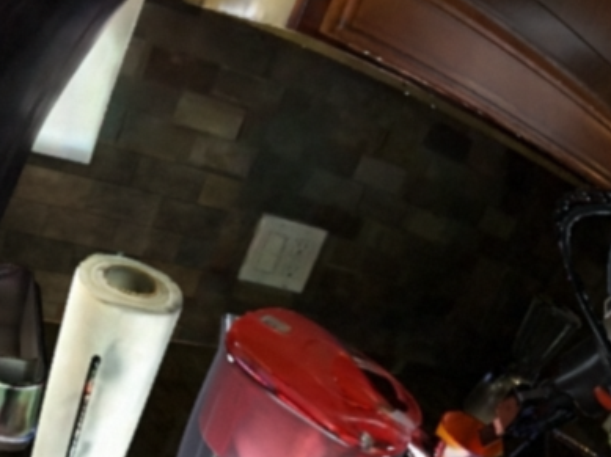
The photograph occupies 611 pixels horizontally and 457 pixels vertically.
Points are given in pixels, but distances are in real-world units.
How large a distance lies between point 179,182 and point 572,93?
1.740 ft

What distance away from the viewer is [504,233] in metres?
1.114

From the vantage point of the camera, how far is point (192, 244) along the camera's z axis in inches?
33.72

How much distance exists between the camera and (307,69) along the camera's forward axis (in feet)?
2.668

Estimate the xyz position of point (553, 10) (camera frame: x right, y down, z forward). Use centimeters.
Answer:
(21.2, -18.9, 44.8)

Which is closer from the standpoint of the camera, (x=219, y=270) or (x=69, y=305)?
(x=69, y=305)

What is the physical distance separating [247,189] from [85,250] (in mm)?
251

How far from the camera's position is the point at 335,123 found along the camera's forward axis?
0.867 metres

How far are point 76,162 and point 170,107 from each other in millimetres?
146

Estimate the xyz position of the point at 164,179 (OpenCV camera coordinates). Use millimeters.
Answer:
(-195, -70, 797)

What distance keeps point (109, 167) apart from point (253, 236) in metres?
0.249

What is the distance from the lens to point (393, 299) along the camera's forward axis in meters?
1.068

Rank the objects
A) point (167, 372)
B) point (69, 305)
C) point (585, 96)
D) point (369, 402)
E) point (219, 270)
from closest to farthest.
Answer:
point (69, 305)
point (369, 402)
point (585, 96)
point (167, 372)
point (219, 270)

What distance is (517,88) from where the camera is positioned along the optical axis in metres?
0.464

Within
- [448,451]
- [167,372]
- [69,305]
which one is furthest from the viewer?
[167,372]

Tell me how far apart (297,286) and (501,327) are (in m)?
0.550

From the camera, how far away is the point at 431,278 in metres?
1.084

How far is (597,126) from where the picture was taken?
522 millimetres

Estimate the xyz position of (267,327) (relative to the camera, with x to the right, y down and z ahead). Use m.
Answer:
(-0.031, 0.083, 0.483)

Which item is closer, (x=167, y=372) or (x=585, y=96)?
(x=585, y=96)

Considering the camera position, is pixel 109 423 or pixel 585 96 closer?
pixel 109 423

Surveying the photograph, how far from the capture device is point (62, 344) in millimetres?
404

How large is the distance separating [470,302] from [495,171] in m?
0.281
